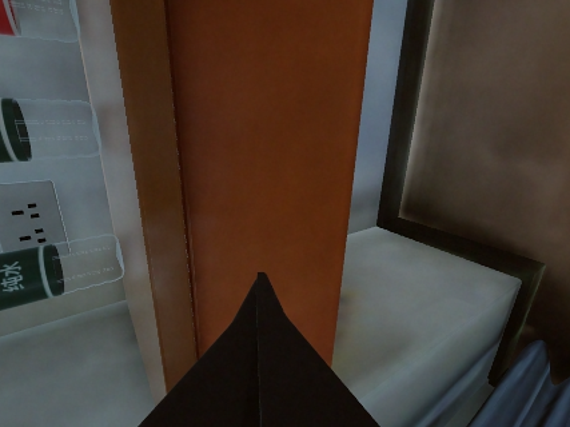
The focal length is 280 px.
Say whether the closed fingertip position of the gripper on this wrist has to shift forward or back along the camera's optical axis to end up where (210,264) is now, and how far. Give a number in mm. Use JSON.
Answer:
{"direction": "forward", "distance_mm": 73}

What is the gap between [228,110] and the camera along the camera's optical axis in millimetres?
161

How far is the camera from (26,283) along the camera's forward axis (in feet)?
0.918

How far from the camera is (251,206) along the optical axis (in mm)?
188

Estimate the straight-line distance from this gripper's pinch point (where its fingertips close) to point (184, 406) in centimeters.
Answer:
6.4

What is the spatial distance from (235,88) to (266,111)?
0.078 ft

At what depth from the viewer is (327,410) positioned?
0.044m

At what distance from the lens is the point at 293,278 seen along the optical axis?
0.755ft

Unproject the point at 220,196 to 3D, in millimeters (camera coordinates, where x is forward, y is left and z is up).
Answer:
(174, 41, 11)

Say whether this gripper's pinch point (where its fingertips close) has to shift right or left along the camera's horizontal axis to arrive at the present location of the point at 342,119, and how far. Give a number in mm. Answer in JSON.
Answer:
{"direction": "right", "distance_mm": 52}

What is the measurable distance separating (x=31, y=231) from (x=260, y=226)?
384 millimetres

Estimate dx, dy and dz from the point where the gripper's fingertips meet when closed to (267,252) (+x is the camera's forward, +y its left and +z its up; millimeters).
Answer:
(96, 3, 0)

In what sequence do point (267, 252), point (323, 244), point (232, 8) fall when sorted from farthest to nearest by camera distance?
point (323, 244) → point (267, 252) → point (232, 8)

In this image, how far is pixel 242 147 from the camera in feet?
0.565

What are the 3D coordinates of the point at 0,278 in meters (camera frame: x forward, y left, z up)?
(0.269, 0.293, -0.066)

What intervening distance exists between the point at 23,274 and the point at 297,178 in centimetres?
31.0

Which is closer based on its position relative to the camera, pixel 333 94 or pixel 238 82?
pixel 238 82

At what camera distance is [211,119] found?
0.515 feet

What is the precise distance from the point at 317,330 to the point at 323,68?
0.222 metres

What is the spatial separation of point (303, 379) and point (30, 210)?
477 millimetres

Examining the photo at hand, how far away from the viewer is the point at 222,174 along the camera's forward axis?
17.0 centimetres

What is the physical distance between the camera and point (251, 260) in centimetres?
20.2

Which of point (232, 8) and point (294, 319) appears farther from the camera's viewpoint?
point (294, 319)

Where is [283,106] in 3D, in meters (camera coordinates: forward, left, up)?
(0.180, 0.001, 0.069)

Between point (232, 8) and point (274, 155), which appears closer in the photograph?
point (232, 8)

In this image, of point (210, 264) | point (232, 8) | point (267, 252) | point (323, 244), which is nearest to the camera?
point (232, 8)

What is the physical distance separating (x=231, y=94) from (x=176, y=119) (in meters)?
0.035
